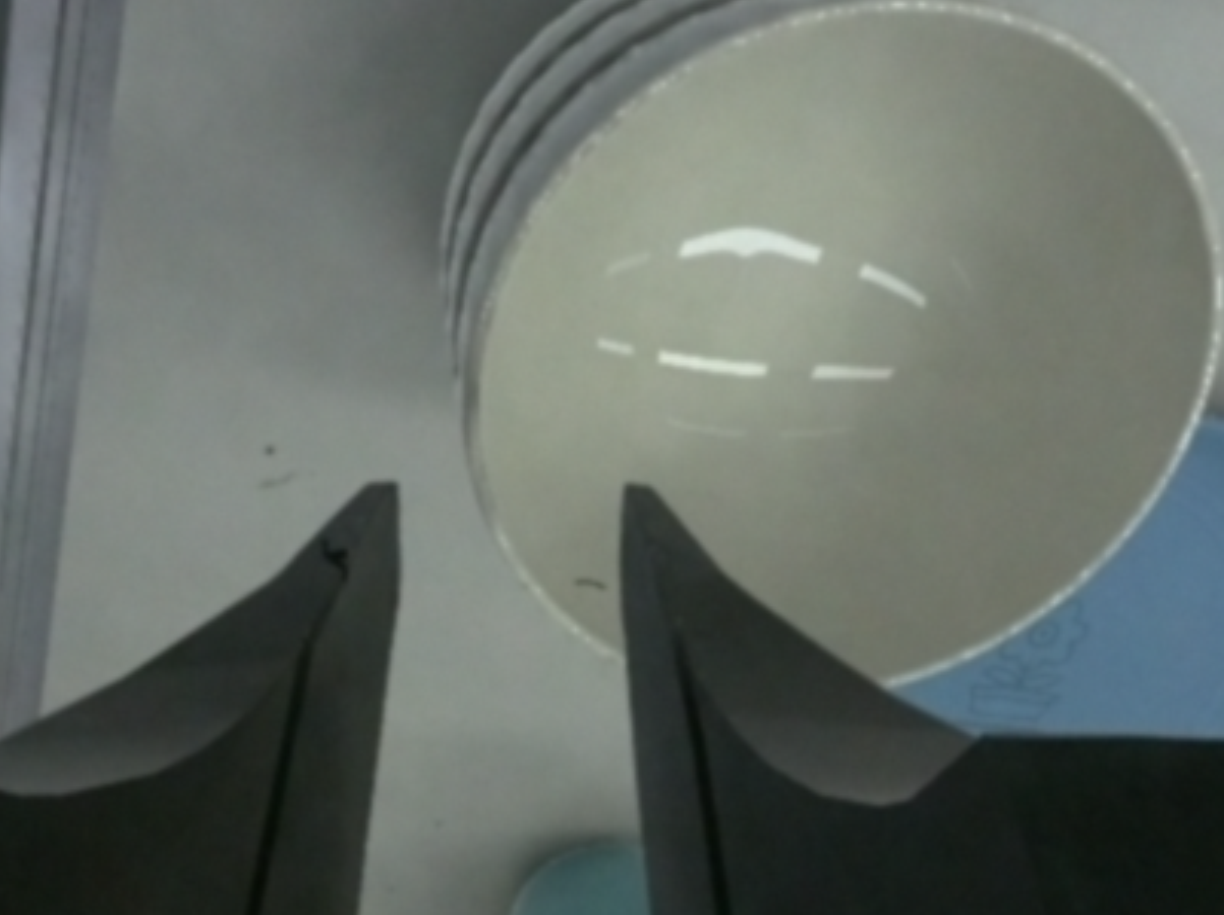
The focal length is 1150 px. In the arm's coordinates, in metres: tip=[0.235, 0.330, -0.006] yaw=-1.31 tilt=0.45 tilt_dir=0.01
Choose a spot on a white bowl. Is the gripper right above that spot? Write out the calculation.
White bowl: at (761, 272)
Where the gripper would land: (475, 351)
Gap right in the image: about 0.060 m
Gap up in the image: about -0.008 m, ignoring height (the point only appears above the landing spot because of the viewpoint)
Image right, in the arm's axes = (cos(yaw), sin(yaw)) = (cos(-1.31), sin(-1.31)) = (0.258, -0.966)
Image up, in the arm's axes = (-sin(yaw), cos(yaw)) = (0.966, 0.258)
Move = gap right * image right + gap up * image up = 0.060 * (0.258, -0.966) + (-0.008) * (0.966, 0.258) = (0.008, -0.060) m
Target = tip + move = (0.235, 0.330) + (0.008, -0.060) = (0.243, 0.270) m
Length of the move = sqrt(0.008^2 + (-0.060)^2) = 0.061 m
Lined up (within 0.02 m)? 0.061 >= 0.02, so no
